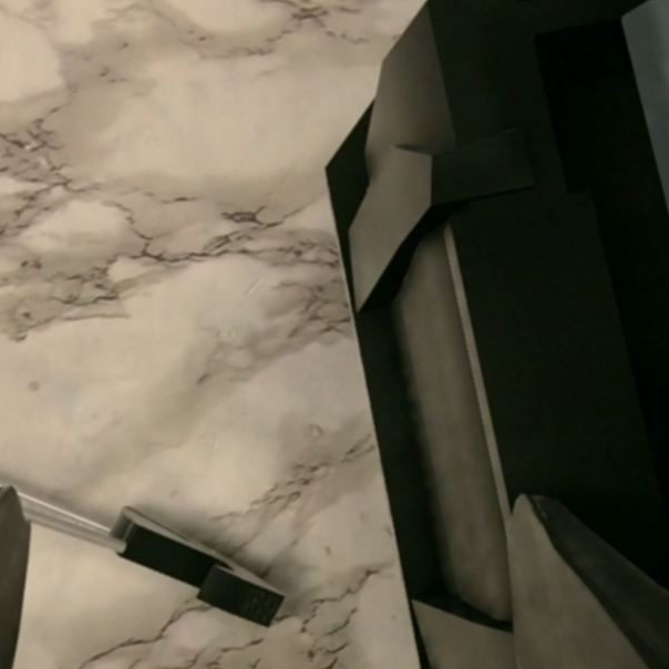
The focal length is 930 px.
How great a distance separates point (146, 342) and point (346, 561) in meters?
0.12

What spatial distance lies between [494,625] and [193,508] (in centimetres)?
21.4

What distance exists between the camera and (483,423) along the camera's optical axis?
17.3 cm

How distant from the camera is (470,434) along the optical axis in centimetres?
17.9

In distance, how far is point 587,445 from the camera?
0.16m

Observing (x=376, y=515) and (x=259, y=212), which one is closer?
(x=376, y=515)

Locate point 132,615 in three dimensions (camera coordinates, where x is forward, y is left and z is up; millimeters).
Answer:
(359, 79, -109)

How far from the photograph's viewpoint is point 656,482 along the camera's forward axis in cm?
15.9

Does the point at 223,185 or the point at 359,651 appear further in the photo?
the point at 223,185

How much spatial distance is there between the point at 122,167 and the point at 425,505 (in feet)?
0.73

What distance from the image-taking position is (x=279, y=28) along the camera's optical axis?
1.311ft

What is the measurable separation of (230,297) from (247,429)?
0.05 meters

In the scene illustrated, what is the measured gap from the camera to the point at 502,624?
170 mm

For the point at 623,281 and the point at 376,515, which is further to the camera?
the point at 376,515

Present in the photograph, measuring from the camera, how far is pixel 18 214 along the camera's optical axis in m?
0.39

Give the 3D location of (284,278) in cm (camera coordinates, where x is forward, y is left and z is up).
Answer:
(38.0, 2.1, 2.3)

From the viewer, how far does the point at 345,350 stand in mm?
374
